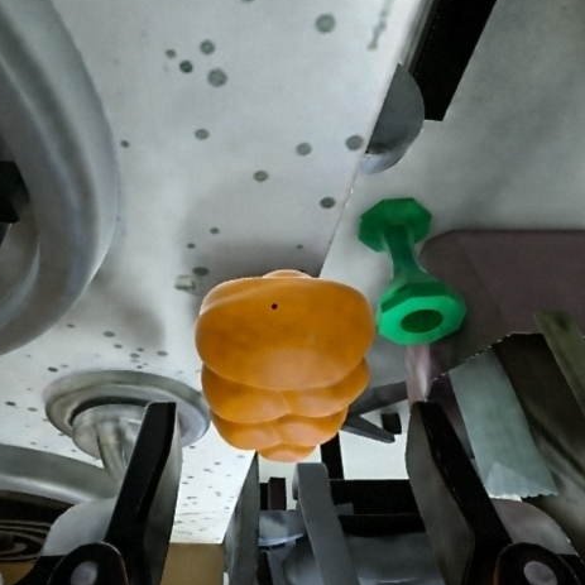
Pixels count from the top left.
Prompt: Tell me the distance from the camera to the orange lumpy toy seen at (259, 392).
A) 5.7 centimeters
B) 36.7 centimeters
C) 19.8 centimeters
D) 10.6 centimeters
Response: D

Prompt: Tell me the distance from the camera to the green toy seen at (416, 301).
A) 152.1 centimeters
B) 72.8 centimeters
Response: B

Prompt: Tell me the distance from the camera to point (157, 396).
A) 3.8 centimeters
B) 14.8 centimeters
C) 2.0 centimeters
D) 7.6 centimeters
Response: B

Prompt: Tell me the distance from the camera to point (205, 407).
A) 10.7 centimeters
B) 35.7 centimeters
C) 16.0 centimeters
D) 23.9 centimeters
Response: C

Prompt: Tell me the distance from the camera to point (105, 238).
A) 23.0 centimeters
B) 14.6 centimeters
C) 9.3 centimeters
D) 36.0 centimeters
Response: C

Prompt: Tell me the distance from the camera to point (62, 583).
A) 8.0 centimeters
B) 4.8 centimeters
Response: A

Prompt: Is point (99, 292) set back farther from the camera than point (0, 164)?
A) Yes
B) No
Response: A

